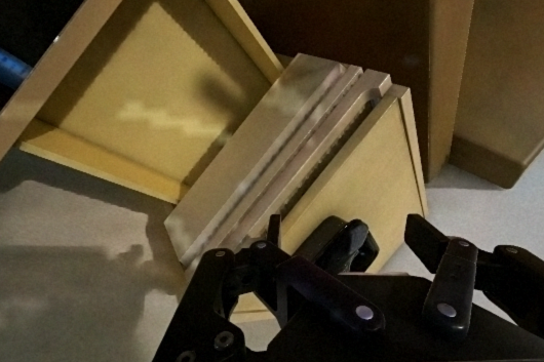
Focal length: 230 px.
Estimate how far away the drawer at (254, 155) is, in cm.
35.6
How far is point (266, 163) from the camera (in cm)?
34.2
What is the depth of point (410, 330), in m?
0.068
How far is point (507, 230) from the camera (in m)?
0.616
